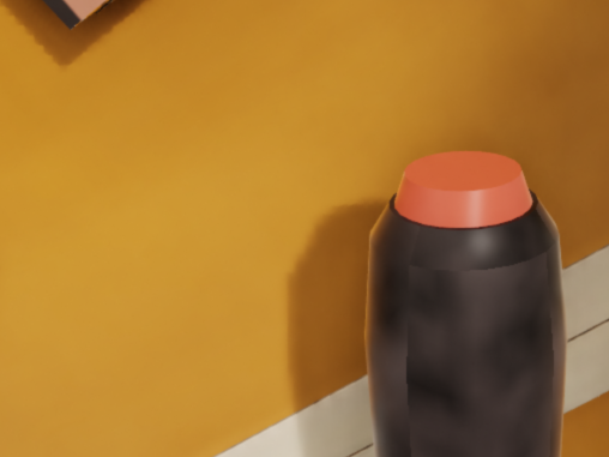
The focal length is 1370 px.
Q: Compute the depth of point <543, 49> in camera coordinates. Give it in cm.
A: Approximately 20.8 cm.
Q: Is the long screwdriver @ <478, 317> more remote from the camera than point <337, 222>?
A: Nope.
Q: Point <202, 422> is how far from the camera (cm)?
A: Around 22.6 cm.
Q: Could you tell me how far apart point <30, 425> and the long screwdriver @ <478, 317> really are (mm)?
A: Around 98 mm, point to point.
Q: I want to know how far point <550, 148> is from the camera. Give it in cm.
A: It's 21.2 cm away.
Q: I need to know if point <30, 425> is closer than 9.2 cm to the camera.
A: Nope.
